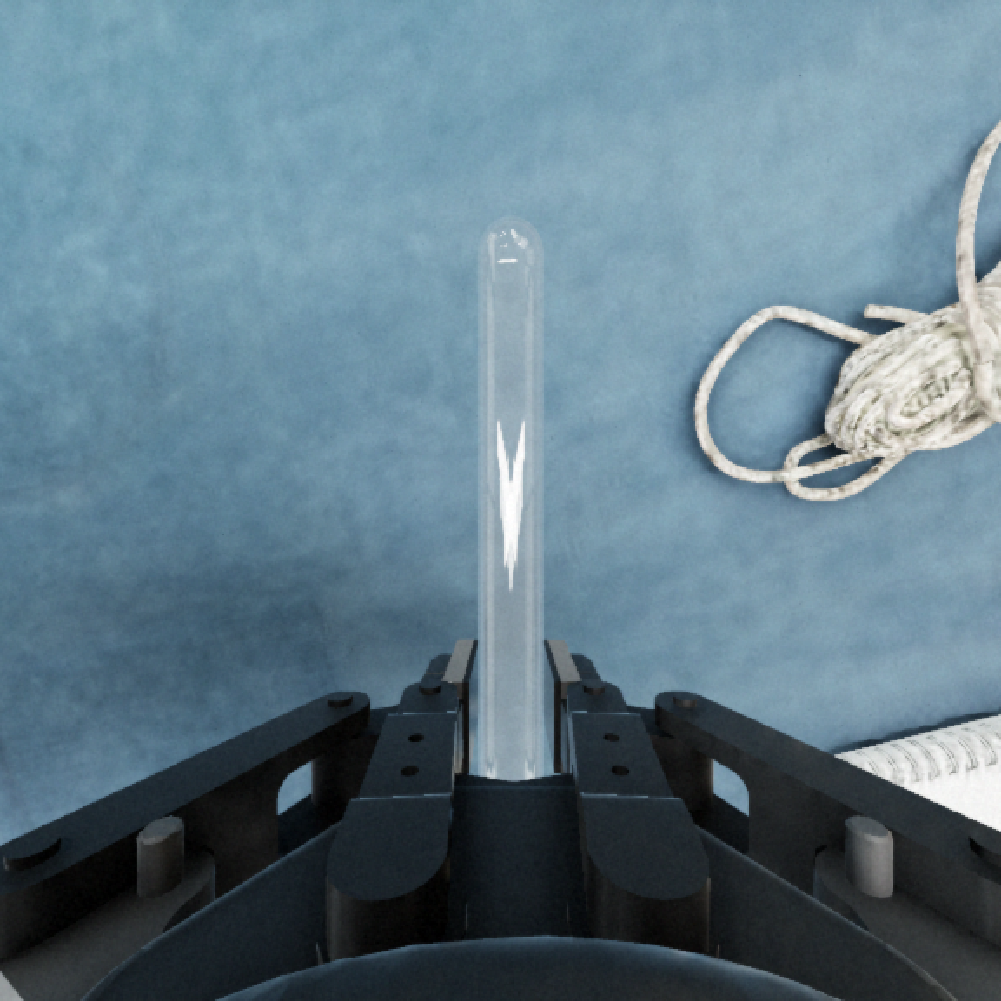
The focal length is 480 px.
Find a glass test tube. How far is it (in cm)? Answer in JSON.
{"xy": [513, 303], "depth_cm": 13.2}
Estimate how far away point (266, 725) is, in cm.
9.0
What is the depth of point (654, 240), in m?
0.210
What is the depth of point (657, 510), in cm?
22.3
